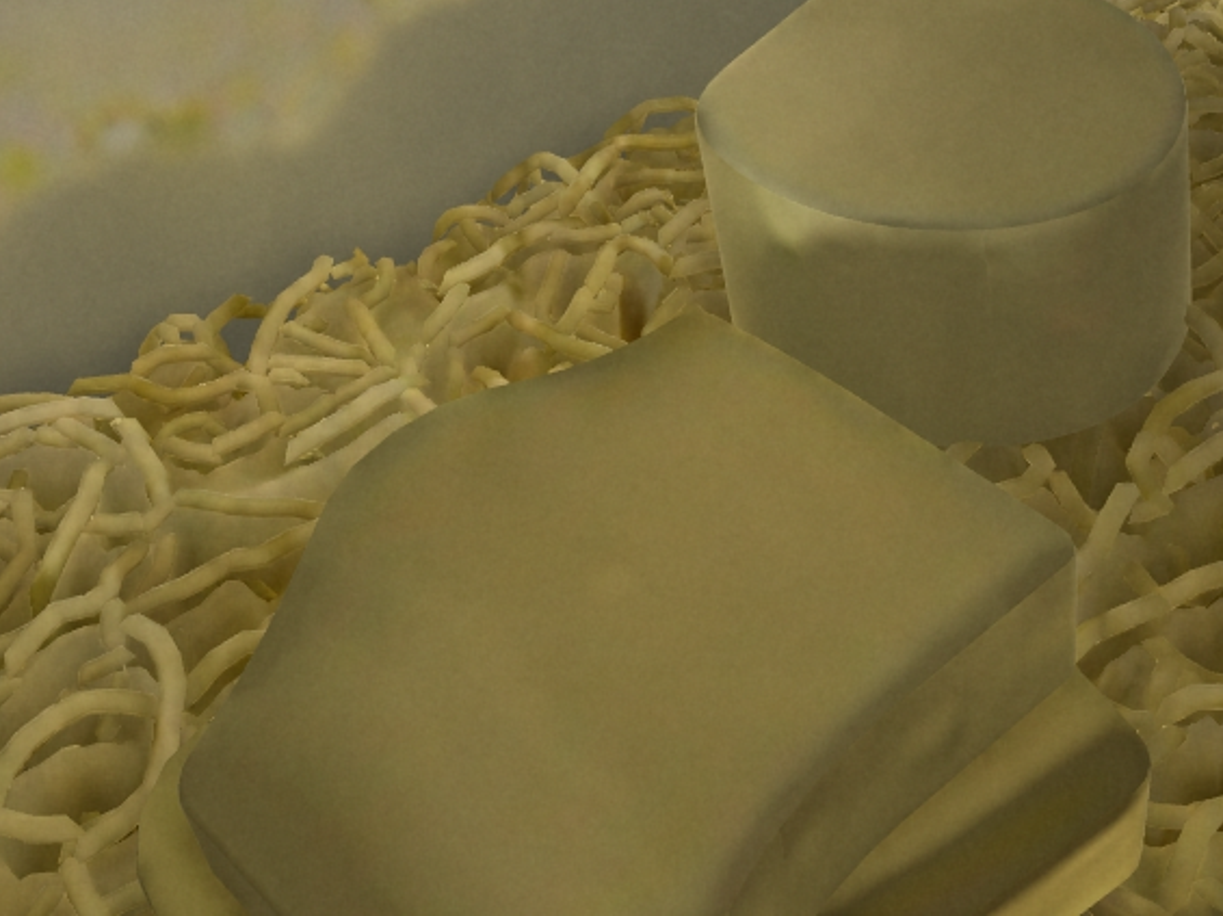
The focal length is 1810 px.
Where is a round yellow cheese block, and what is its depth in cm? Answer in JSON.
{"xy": [990, 128], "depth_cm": 25.5}
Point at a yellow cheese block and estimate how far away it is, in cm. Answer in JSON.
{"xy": [724, 587], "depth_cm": 19.3}
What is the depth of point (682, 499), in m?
0.202
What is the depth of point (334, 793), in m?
0.184
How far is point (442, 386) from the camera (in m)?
0.290
